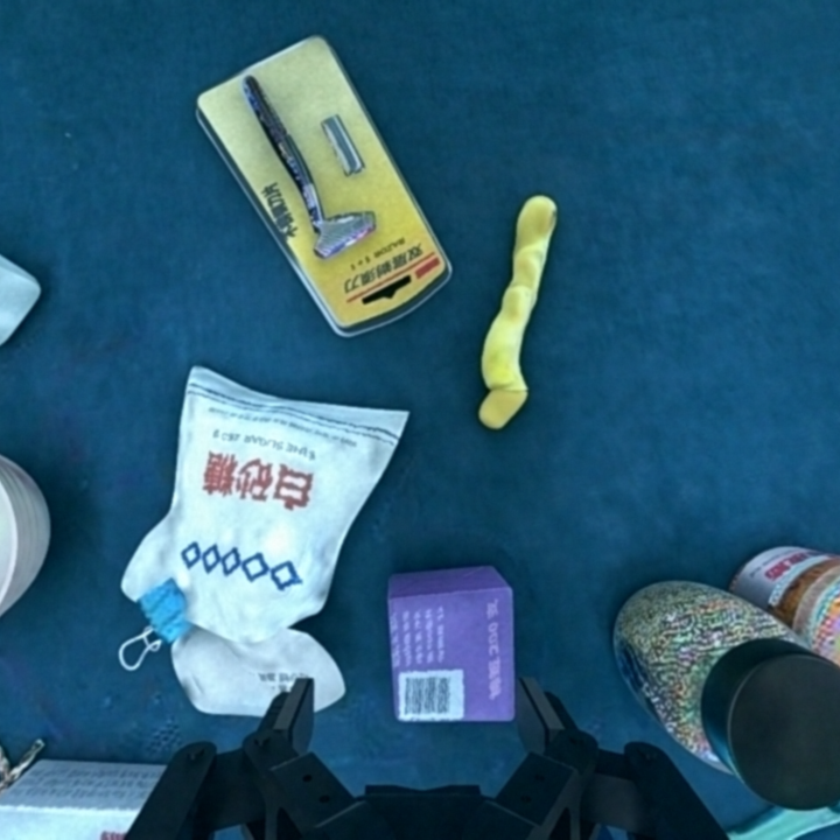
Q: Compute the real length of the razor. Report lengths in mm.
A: 193 mm
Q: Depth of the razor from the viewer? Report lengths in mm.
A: 287 mm
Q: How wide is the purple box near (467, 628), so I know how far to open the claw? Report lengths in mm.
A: 66 mm
